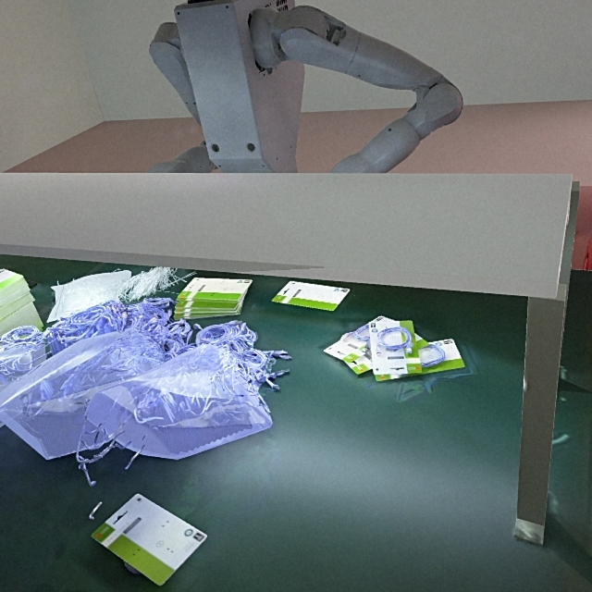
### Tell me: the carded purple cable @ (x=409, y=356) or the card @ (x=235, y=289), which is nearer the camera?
The carded purple cable.

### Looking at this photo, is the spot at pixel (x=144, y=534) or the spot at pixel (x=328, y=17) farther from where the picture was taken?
The spot at pixel (x=328, y=17).

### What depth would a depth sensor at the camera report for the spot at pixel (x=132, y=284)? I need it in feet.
5.8ft.

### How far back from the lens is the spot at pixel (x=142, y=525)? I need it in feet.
3.3ft.

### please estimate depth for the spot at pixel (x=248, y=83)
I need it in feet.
5.4ft.

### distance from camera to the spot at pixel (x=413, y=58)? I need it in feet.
5.5ft.

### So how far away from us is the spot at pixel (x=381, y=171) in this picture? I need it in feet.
5.6ft.

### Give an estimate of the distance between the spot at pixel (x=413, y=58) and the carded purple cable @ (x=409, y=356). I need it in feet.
2.8ft.

